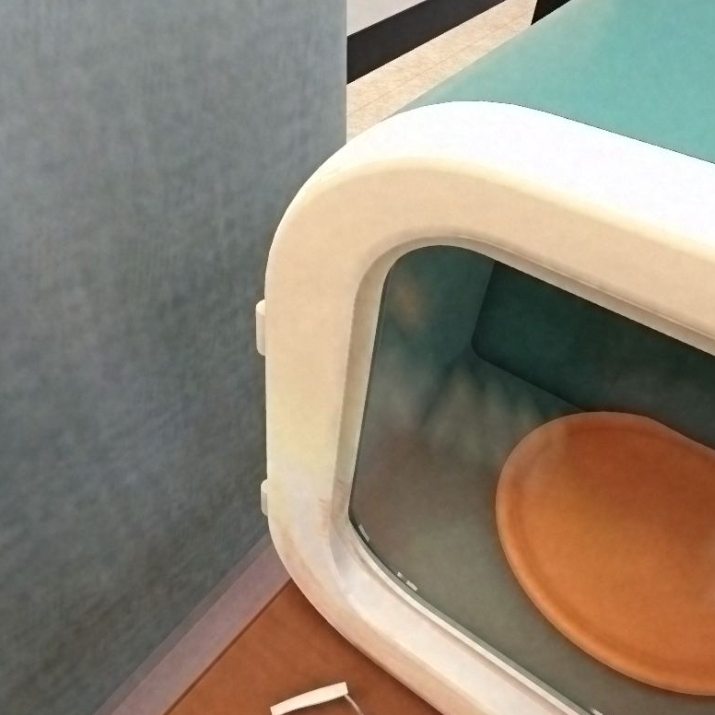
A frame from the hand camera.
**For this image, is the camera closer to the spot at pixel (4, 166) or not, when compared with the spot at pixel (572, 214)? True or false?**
false

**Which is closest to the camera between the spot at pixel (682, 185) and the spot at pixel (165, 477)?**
spot at pixel (682, 185)

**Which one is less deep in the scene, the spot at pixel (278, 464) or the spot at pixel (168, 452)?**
spot at pixel (278, 464)

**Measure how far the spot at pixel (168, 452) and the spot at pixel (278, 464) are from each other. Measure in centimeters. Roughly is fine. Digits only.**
7

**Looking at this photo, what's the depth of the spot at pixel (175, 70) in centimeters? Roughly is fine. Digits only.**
15

